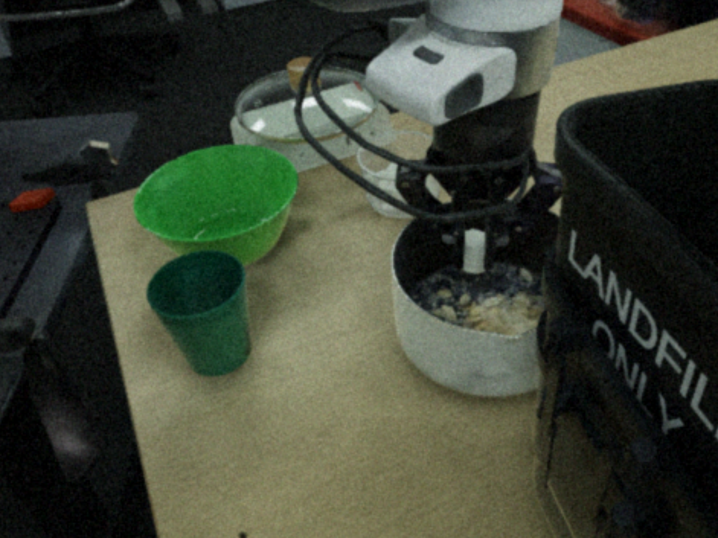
which is nearer, the green bowl near [240, 208] or the dark green cup near [220, 340] dark green cup
How far back from the lens is the spot at [270, 422], in centimeters? Just the number. 52.1
What is the distance between the camera and the spot at [308, 372], in centimeters? Just the number. 55.3
How much distance separates the camera from the spot at [569, 252], in centimeters? Just the number. 28.9
